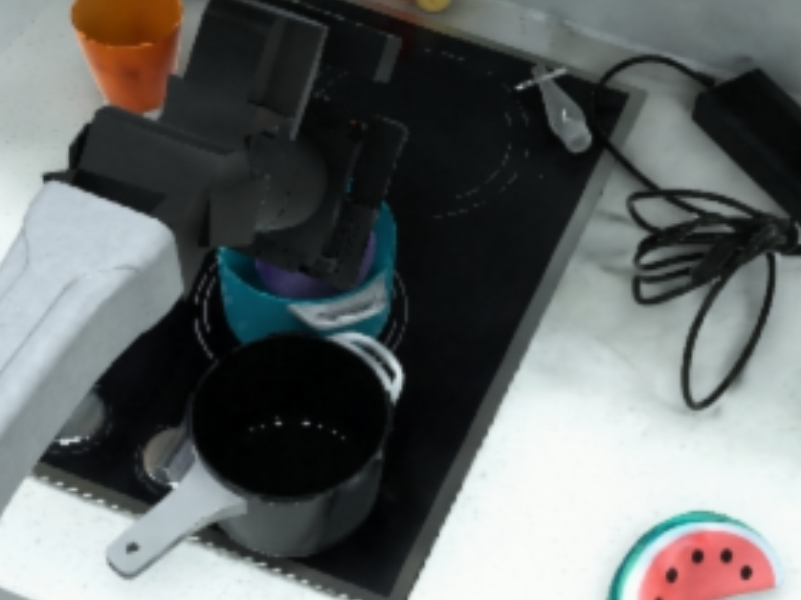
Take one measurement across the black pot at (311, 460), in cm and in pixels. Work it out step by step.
True size ~ 12.1 cm
Edge pixels: (184, 423), (364, 522)
Size in the image = sqrt((364 - 184)**2 + (522 - 423)**2) = 205 px
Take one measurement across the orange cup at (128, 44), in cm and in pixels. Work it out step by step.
True size ~ 6.8 cm
Edge pixels: (81, 44), (180, 44)
Size in the image = 180 - 81 = 99 px
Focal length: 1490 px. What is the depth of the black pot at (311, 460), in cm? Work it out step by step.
Distance = focal length * true size / size in the image = 1490 * 12.1 / 205 = 87.9 cm
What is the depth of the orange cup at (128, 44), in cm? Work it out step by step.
Distance = focal length * true size / size in the image = 1490 * 6.8 / 99 = 102.3 cm
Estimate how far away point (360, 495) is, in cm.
85.4
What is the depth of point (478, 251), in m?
1.052
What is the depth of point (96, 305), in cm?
62.4
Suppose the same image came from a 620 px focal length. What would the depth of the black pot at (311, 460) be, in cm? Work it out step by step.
Distance = focal length * true size / size in the image = 620 * 12.1 / 205 = 36.6 cm
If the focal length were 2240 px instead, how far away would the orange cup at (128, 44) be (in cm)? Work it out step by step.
Distance = focal length * true size / size in the image = 2240 * 6.8 / 99 = 153.9 cm
